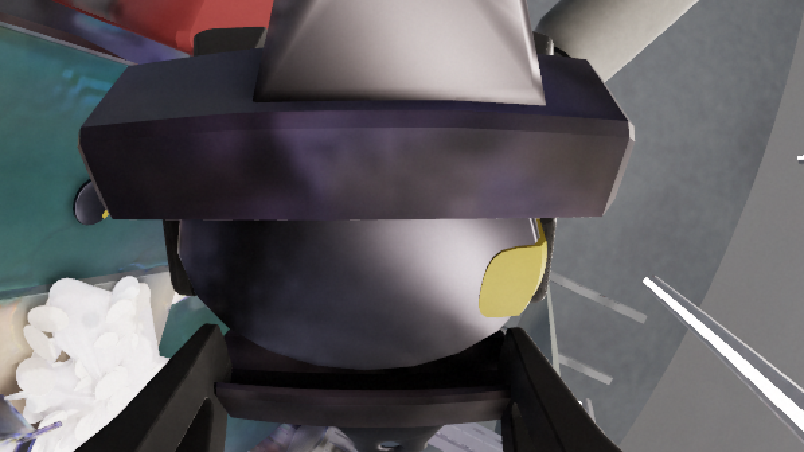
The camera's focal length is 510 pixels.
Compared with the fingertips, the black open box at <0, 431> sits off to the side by 33.1 centimetres left.
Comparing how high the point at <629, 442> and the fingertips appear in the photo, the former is lower.
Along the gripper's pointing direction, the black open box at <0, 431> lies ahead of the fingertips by 6.2 centimetres.
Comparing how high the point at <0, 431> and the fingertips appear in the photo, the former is lower.
